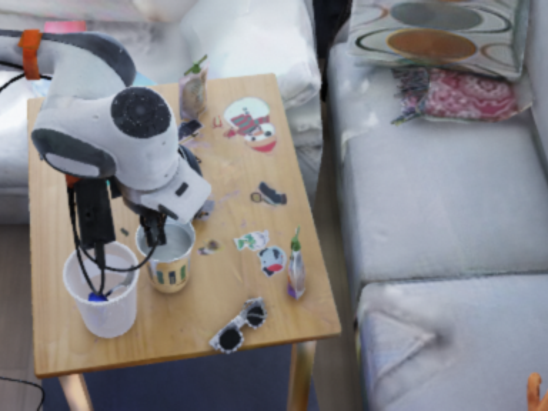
The pink patterned cloth at (457,92) from the pouch at (293,286), distance, in meters? Reply in plain English.

approx 1.19 meters

need distance the spot at pixel (83,82) to the spot at pixel (493,96)
Report lengths in meters. Reply in plain English.

Roughly 1.64 meters.

Please determine whether the pouch at (293,286) is closer to the camera than the spot at pixel (428,113).

yep

Estimate depth: the pink patterned cloth at (457,92). Report lengths in meters. Reply in plain English.

Looks like 2.44 meters.

What's the distance from my viewpoint to the spot at pixel (83,82), in meters? Reply in plain English.

Estimated at 1.05 meters.

At what distance from the camera does the spot at pixel (333,361) appear, in meters? Reply in plain English.

2.44 meters or so.

distance camera the spot at pixel (417,29)
Report lengths in meters. Reply in plain English.

2.43 meters.

